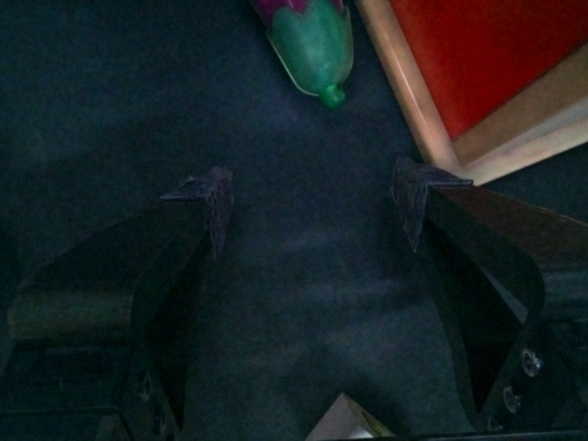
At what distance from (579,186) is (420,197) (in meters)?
0.09

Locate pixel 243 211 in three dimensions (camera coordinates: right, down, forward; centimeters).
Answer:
(-1.8, -0.3, 17.1)

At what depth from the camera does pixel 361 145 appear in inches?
6.89

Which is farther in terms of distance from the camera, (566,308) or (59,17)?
(59,17)

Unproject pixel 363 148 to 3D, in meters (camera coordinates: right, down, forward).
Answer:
(0.026, -0.027, 0.175)

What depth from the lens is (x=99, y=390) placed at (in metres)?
0.07

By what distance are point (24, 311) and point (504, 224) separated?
87 millimetres

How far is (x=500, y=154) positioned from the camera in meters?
0.17

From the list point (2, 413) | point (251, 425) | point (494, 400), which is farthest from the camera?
point (251, 425)

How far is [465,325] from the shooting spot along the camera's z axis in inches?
4.37

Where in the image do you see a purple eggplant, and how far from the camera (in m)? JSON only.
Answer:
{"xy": [300, 47], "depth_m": 0.152}

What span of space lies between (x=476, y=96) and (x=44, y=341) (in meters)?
0.12

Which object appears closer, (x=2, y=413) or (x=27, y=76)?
(x=2, y=413)

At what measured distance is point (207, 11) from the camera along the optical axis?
179 millimetres

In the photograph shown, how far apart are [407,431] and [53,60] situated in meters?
0.19

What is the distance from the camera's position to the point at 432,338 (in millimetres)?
168

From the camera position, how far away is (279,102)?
176 mm

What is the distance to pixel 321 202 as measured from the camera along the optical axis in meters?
0.17
